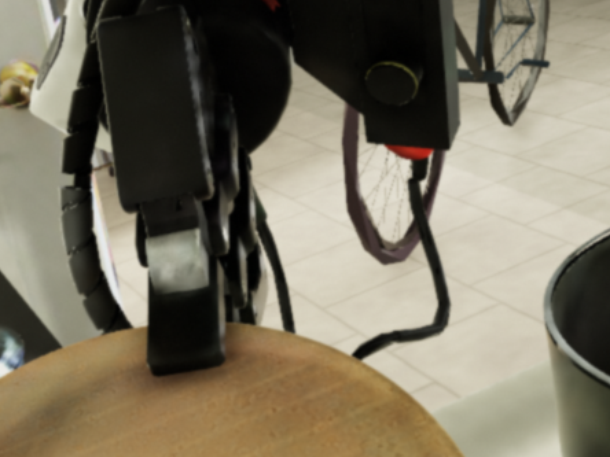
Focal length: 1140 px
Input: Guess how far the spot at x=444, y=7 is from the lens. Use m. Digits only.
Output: 0.428
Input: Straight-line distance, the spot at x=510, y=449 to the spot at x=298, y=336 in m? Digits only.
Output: 0.235
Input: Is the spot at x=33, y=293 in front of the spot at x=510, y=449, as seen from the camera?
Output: Nope
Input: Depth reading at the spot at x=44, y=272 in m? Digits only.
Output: 1.624
